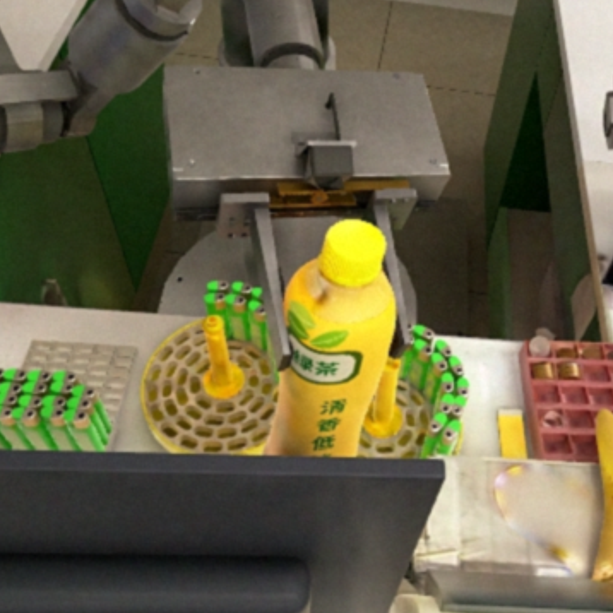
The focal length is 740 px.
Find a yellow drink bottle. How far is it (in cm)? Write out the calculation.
Pixel: (315, 403)
Edge pixels: (292, 355), (383, 368)
Span in the image = √((383 - 292)² + (368 - 355)²) = 92 px
Real span ≈ 5.1 cm
Depth = focal length · real span / span in the image = 740 · 5.1 / 92 = 41.0 cm
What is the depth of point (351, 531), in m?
0.354
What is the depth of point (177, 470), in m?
0.299
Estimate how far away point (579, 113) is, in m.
1.079
